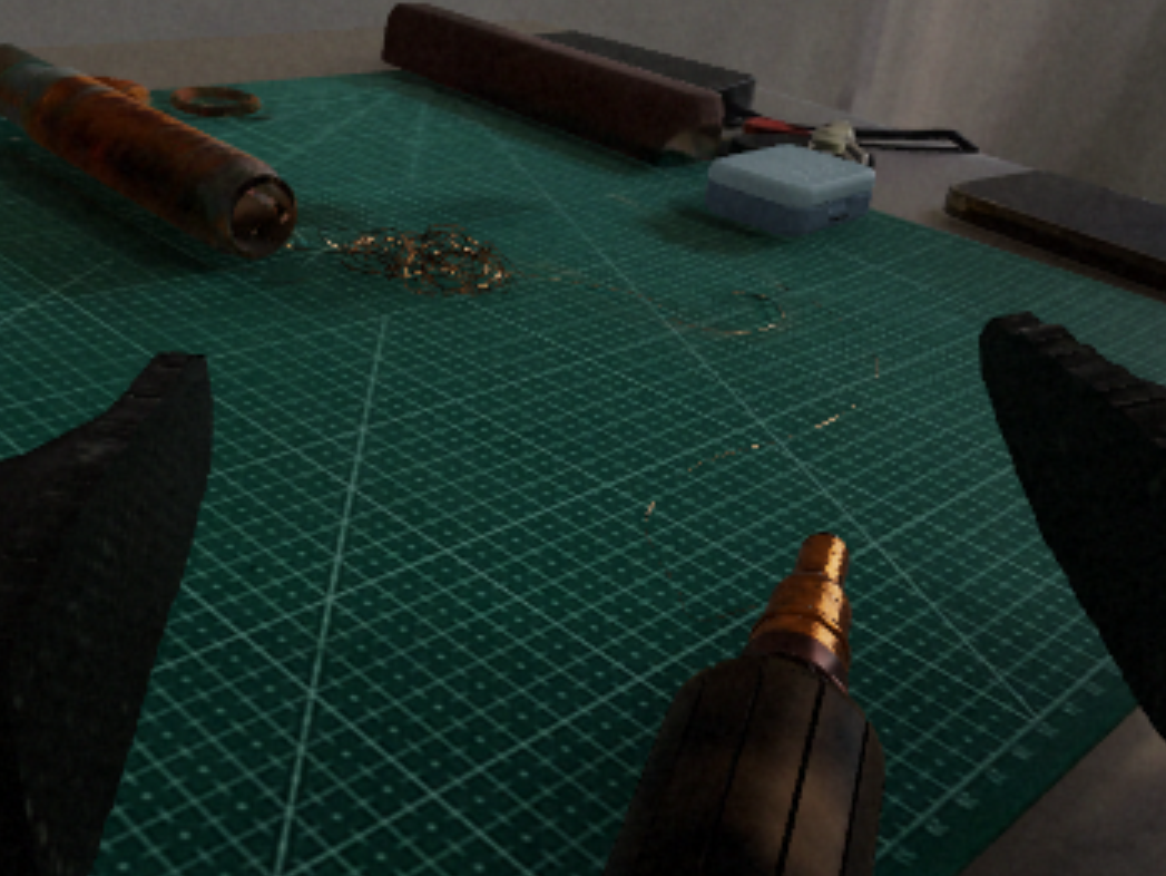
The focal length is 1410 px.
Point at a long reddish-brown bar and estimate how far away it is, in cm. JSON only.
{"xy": [643, 112], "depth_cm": 58.3}
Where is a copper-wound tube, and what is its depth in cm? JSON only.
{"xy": [225, 192], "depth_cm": 41.0}
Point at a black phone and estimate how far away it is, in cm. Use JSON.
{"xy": [1137, 239], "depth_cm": 52.4}
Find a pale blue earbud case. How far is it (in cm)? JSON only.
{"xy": [773, 185], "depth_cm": 50.5}
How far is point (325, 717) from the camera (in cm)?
22.9
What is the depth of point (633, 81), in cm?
59.8
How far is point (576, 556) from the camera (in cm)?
28.5
